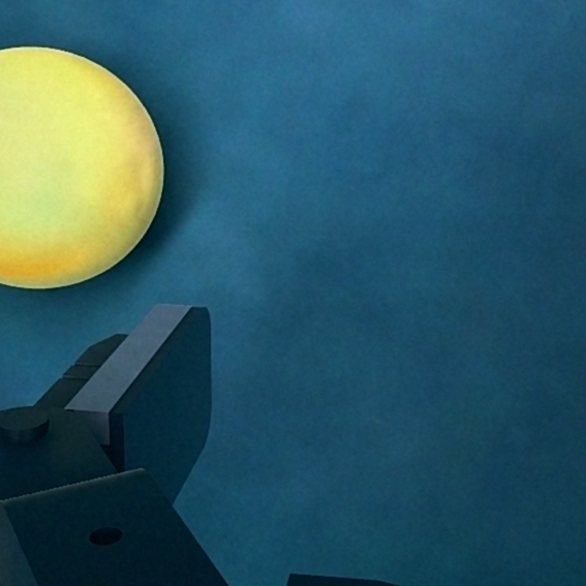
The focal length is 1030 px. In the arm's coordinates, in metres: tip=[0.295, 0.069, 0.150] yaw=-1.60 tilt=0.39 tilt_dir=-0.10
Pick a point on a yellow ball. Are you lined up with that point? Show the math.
Yellow ball: at (73, 152)
Going straight down, the gripper lands at: (454, 362)
Offset right in the image ≈ -0.078 m
Offset up in the image ≈ 0.036 m
Image right, in the arm's axes = (cos(yaw), sin(yaw)) = (cos(-1.60), sin(-1.60)) = (-0.029, -1.000)
Image up, in the arm's axes = (-sin(yaw), cos(yaw)) = (1.000, -0.029)
Move = offset right × image right + offset up × image up = -0.078 × (-0.029, -1.000) + 0.036 × (1.000, -0.029) = (0.038, 0.077) m
Goal = tip + move = (0.295, 0.069) + (0.038, 0.077) = (0.333, 0.146) m
Length of the move = √(0.038² + 0.077²) = 0.086 m
Lined up (within 0.02 m)? 0.086 ≥ 0.02, so no
